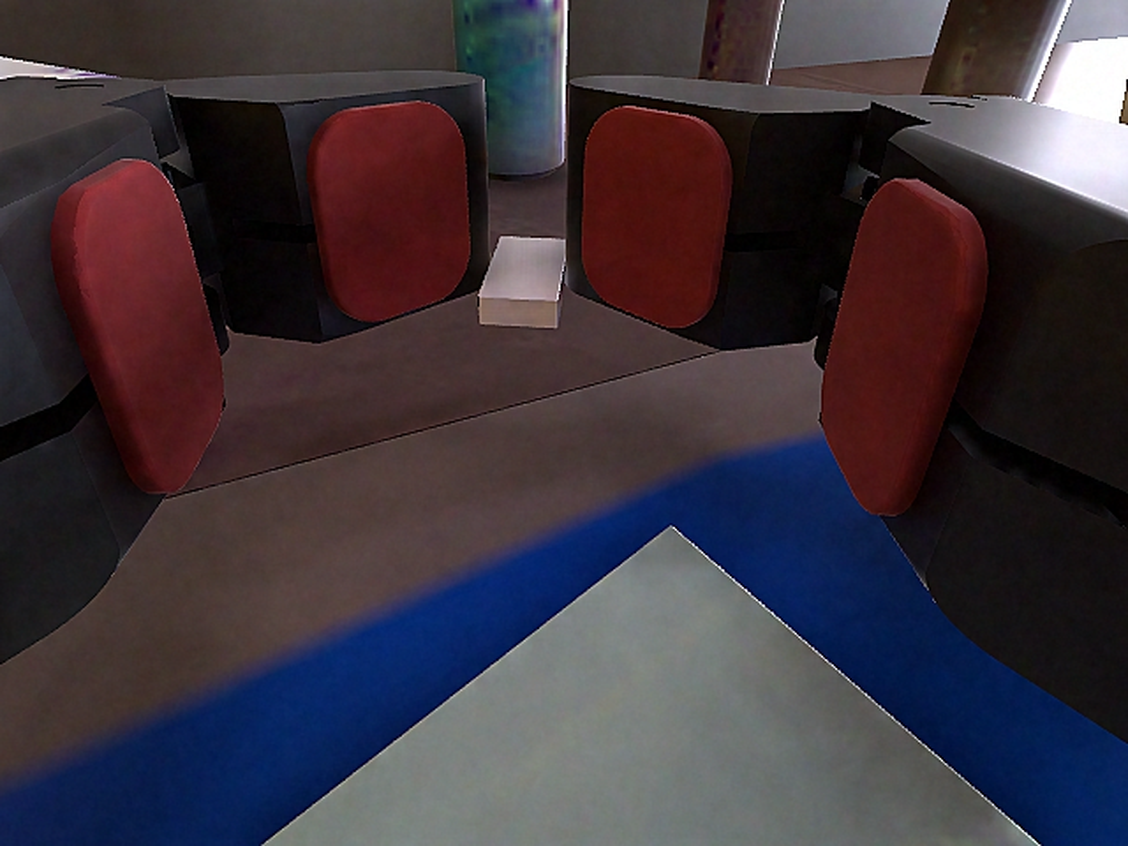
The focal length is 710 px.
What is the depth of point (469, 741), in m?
0.101
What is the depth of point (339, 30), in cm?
37.0
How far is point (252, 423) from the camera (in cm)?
16.6
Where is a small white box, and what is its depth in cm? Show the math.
Position in the image: (526, 277)
Endpoints: (484, 280), (565, 283)
Size in pixels = √((565 - 484)² + (283 - 280)²) = 81 px
Actual size ≈ 1.6 cm
Depth = focal length × actual size / size in pixels = 710 × 1.6 / 81 = 14.0 cm
